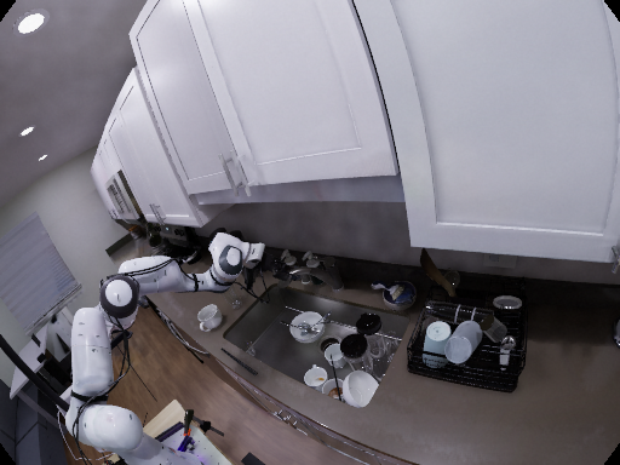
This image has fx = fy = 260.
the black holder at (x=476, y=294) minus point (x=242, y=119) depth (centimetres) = 12.2
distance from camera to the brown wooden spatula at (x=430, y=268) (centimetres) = 70.9
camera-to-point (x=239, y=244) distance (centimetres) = 89.2
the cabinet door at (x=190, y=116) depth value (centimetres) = 68.3
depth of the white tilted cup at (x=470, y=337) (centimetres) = 50.4
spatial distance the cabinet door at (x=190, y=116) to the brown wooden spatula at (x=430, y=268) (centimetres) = 86.3
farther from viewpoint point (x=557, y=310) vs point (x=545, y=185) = point (x=557, y=310)
